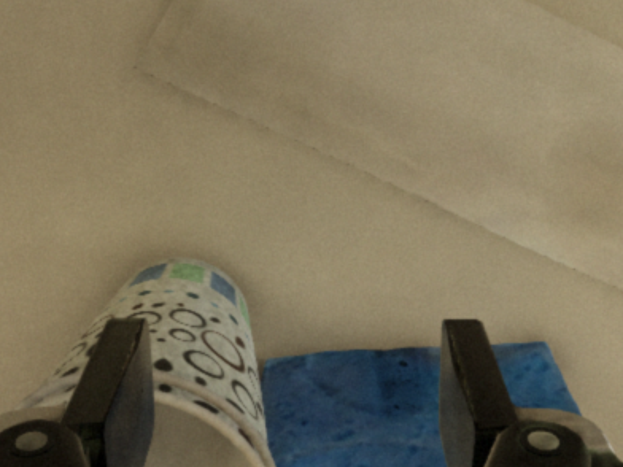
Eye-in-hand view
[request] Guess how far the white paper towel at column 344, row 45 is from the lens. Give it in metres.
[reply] Depth: 0.357 m.
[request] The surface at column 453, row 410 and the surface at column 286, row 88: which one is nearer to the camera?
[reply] Pretty sure it's the surface at column 453, row 410.
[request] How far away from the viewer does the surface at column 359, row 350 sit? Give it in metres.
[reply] Estimated at 0.406 m.
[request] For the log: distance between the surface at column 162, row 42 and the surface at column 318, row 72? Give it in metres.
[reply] About 0.057 m, straight-line.
